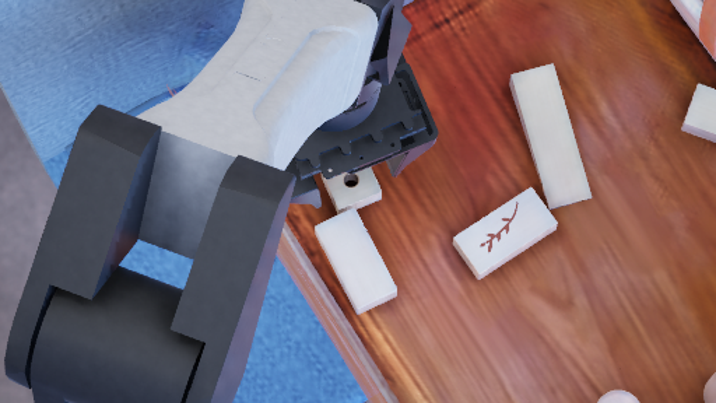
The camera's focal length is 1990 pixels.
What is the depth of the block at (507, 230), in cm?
128.5
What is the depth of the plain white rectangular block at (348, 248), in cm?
126.6
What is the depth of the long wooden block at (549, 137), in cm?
131.2
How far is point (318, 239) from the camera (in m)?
1.282
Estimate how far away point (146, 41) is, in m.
1.504
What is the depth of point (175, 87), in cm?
158.5
